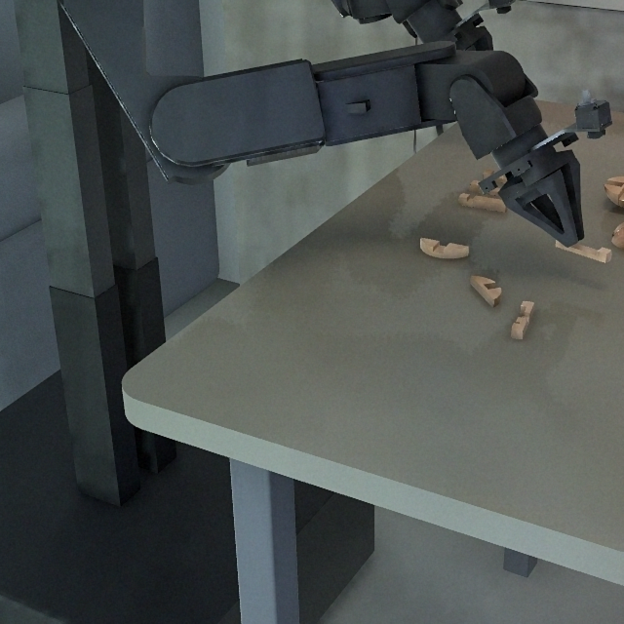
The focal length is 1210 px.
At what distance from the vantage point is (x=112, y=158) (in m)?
1.641

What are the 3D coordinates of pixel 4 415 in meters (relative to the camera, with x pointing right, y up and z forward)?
(-0.514, -0.174, 2.029)

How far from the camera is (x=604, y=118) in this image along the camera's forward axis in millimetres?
1141

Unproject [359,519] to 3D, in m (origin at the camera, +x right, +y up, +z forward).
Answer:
(0.075, -0.330, 1.933)

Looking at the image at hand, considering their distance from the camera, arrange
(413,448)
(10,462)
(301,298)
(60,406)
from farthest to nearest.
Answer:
(60,406)
(10,462)
(301,298)
(413,448)

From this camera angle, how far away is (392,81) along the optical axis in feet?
3.987

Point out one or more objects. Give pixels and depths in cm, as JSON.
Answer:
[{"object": "light wooden bar", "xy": [479, 204], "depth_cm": 139.7}]

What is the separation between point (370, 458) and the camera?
976mm

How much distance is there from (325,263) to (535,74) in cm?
75.5

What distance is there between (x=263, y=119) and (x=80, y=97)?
1.420ft

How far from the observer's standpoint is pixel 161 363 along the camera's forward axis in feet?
3.658

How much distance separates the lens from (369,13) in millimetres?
1527

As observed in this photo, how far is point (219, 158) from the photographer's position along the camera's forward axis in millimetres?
1173

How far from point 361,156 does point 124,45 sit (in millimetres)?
966

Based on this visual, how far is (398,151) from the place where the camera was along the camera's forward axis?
2.067 meters

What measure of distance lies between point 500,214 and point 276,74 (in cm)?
34.6

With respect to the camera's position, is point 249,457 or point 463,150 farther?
point 463,150

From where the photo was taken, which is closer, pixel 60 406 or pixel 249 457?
pixel 249 457
